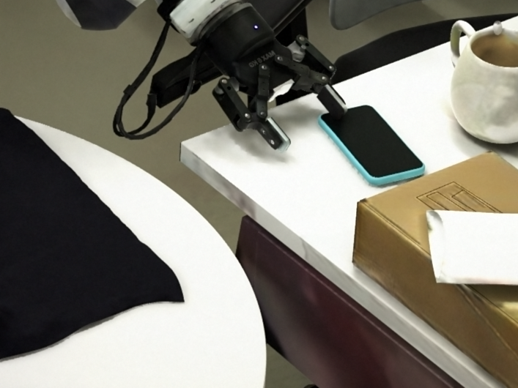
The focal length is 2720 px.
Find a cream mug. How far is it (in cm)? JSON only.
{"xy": [497, 64], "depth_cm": 310.1}
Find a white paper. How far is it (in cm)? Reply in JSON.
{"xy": [466, 243], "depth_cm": 269.3}
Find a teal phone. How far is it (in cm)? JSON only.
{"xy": [387, 156], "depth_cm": 298.9}
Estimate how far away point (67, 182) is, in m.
2.90
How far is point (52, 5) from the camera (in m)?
4.70
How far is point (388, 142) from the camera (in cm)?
301.3
